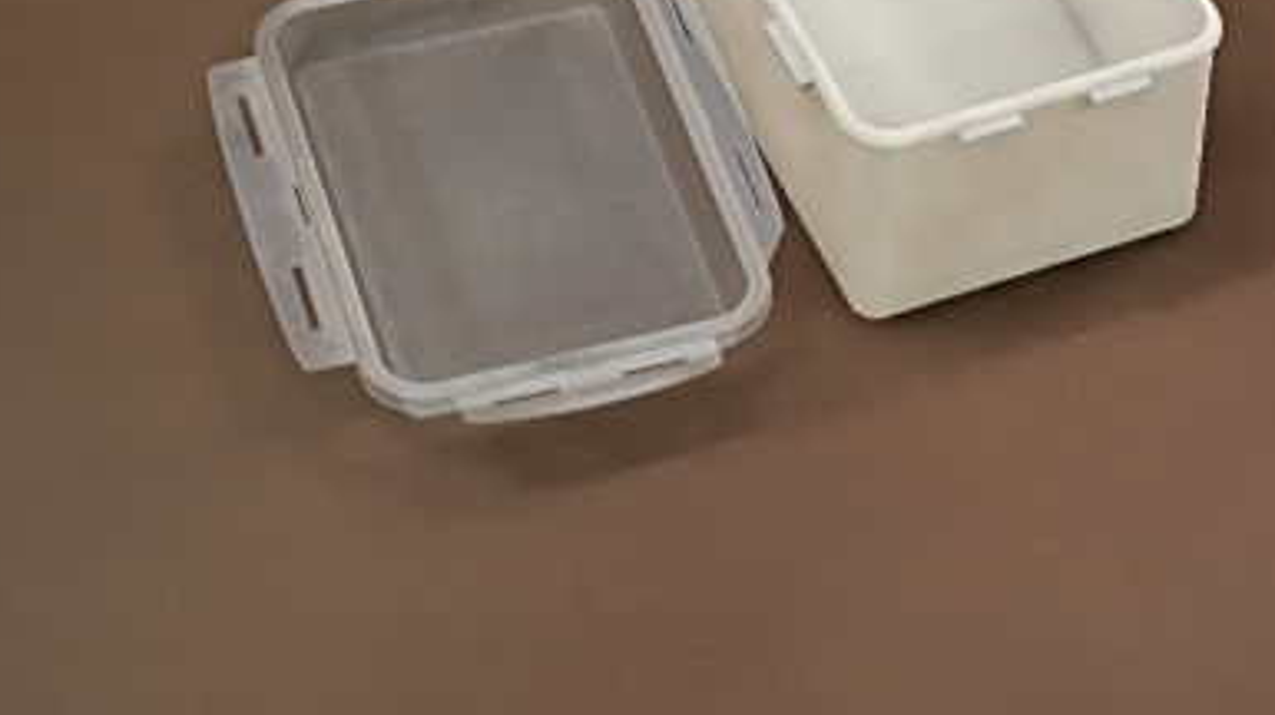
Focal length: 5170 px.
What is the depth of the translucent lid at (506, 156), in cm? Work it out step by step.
Physical size ~ 19.0 cm
Opposite edges: (252, 241), (731, 81)
Size in the image = sqrt((731 - 252)**2 + (241 - 81)**2) = 505 px
Depth = focal length * physical size / size in the image = 5170 * 19.0 / 505 = 194.5 cm
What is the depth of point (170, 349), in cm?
191.8
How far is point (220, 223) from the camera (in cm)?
196.4
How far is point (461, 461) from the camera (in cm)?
188.1
